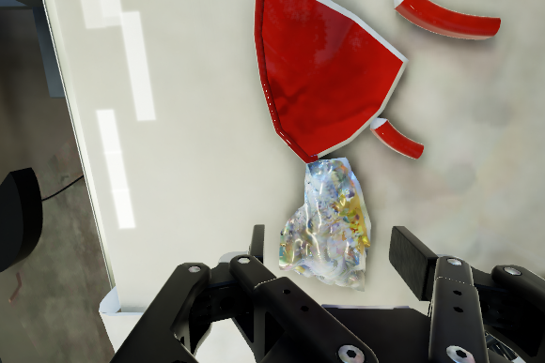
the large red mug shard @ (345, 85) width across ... 8.1cm.
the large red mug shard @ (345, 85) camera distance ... 16.1cm.
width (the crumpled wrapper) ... 4.9cm.
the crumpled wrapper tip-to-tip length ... 7.7cm.
